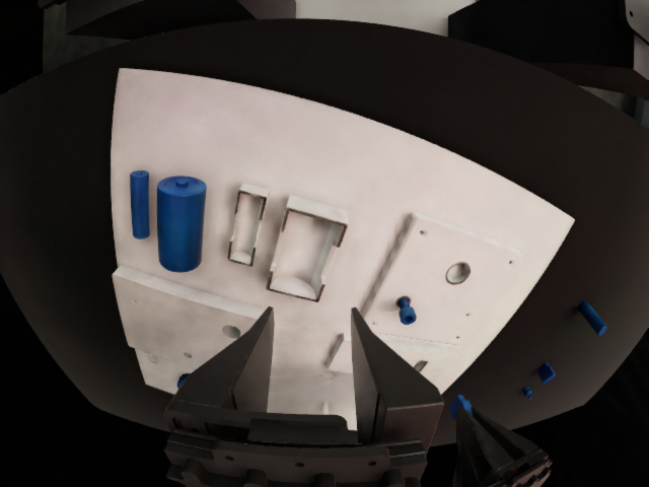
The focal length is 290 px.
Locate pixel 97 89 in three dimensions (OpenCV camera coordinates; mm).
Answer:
(-171, -116, 150)

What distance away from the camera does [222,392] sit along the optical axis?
0.086m

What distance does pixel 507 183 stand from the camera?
180 mm

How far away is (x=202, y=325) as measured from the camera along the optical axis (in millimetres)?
232

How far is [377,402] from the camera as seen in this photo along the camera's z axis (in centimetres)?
8.9

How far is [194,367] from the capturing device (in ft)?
0.877

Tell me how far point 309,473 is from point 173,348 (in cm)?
24.2

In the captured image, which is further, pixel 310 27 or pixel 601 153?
pixel 601 153

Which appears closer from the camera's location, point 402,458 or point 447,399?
point 402,458

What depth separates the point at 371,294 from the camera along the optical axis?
0.229 m

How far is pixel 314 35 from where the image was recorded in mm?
143

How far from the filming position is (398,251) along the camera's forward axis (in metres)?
0.199

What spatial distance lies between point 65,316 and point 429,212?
1.487 feet

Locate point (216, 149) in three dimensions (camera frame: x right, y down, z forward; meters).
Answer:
(-0.070, -0.060, 0.172)

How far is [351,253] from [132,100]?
0.192 metres

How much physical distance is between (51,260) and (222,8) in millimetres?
322

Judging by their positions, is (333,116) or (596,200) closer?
(333,116)
